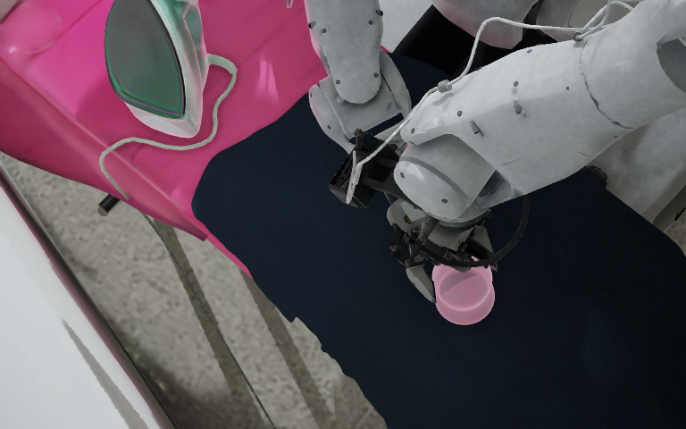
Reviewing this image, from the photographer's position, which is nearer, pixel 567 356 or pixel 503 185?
pixel 503 185

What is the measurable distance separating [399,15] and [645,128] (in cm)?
40.9

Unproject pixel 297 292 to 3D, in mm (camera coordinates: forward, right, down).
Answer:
(1784, -52, 90)

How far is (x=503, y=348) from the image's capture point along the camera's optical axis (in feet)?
5.714

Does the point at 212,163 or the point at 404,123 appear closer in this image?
the point at 404,123

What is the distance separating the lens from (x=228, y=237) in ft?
5.953

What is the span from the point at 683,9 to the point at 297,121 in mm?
812

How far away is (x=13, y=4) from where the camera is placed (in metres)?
1.936

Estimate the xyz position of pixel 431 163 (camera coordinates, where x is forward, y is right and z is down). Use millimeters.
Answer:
(1324, 76, -44)

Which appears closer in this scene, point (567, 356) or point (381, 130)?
point (567, 356)

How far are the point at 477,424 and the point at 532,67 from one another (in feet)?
1.946

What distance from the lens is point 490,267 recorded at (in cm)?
177.4

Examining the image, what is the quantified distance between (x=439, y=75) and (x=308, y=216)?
235mm

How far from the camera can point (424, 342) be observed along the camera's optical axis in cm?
175.1

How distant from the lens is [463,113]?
50.26 inches

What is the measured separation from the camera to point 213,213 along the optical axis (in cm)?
182.6

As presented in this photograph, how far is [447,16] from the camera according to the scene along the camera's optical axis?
193.0 centimetres
